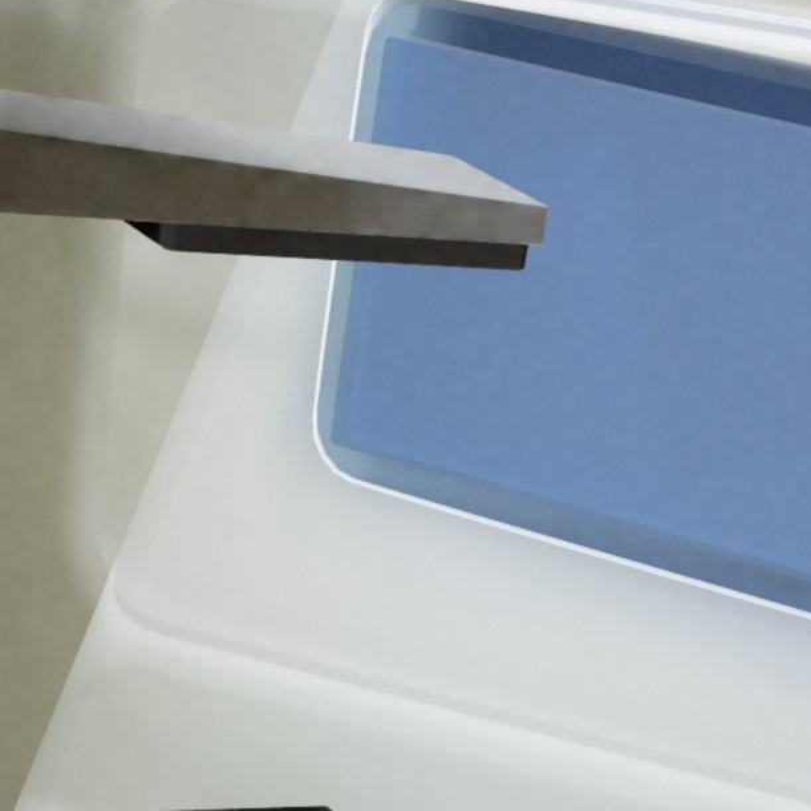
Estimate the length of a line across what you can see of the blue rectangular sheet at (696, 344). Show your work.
Actual size ≈ 5.2 cm
Edge pixels: (653, 536), (748, 118)
Size in pixels = sqrt((748 - 653)^2 + (536 - 118)^2) = 429 px
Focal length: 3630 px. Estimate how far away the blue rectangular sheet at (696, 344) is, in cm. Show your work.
Distance from the camera = focal length * actual size / size in pixels = 3630 * 5.2 / 429 = 44.0 cm
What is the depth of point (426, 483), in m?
0.459
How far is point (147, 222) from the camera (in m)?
0.365
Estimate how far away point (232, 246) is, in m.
0.364
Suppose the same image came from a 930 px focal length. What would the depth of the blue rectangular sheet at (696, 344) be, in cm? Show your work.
Distance from the camera = focal length * actual size / size in pixels = 930 * 5.2 / 429 = 11.3 cm
